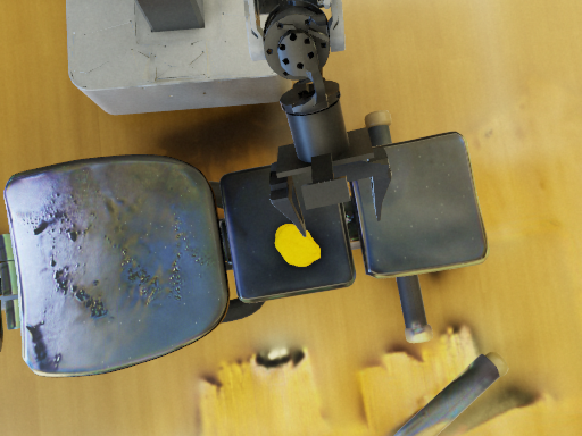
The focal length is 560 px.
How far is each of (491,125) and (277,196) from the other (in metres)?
1.055

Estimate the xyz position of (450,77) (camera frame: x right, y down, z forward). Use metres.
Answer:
(0.425, -0.374, 1.492)

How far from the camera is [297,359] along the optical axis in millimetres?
1419

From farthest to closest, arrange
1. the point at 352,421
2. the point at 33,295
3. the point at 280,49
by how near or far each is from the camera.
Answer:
the point at 352,421, the point at 33,295, the point at 280,49

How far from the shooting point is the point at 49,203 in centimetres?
101.3

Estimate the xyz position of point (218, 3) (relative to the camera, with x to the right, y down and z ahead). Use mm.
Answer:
(-163, -484, 1264)

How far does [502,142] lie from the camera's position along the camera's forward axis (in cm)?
147.2

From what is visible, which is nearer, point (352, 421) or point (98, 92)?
point (98, 92)

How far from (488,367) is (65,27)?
1405 mm

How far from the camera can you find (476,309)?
56.19 inches

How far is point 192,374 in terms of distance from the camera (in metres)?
1.417

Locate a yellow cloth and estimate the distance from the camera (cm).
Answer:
[304, 246], 96.8 cm

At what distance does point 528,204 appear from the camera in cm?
145.4

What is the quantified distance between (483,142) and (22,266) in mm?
1130

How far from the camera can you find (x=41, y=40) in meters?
1.515

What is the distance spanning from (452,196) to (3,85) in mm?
1217

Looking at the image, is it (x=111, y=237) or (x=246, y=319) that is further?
(x=246, y=319)

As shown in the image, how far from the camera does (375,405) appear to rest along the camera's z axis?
1.404 metres
